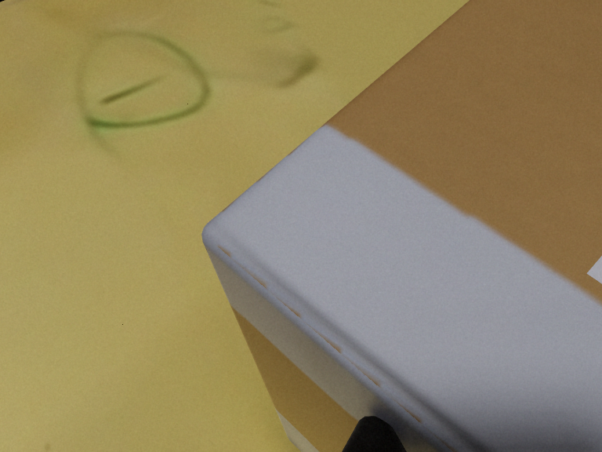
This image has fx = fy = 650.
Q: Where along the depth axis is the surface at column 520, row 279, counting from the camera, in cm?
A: 10.3 cm.
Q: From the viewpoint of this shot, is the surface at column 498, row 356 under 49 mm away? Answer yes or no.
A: No.
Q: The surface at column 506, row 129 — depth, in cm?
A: 12.0 cm.
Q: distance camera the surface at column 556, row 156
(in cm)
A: 11.6 cm.
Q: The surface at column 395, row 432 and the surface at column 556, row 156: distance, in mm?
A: 57 mm.
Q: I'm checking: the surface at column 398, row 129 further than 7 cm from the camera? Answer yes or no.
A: Yes.
